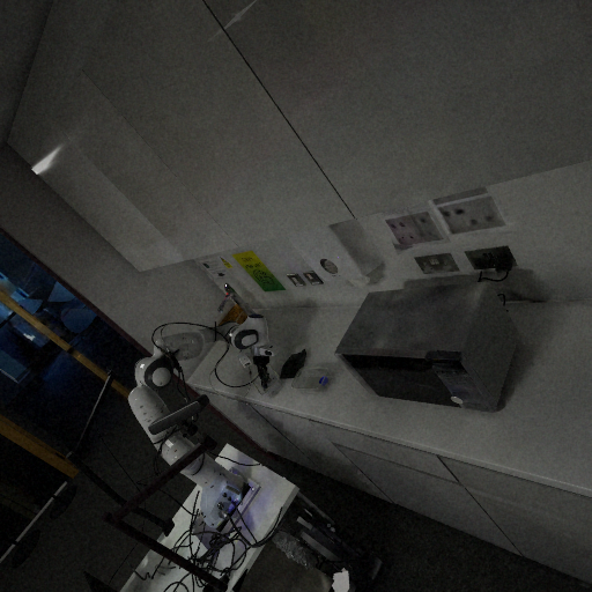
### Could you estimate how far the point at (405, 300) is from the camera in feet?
The camera is 4.7 feet from the point at (405, 300).

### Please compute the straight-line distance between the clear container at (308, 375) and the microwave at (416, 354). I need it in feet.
Roughly 2.4 feet in a straight line.

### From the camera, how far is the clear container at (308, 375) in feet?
Depth: 6.2 feet.

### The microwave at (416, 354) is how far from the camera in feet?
Around 4.0 feet.

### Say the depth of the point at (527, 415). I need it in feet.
Around 3.8 feet.

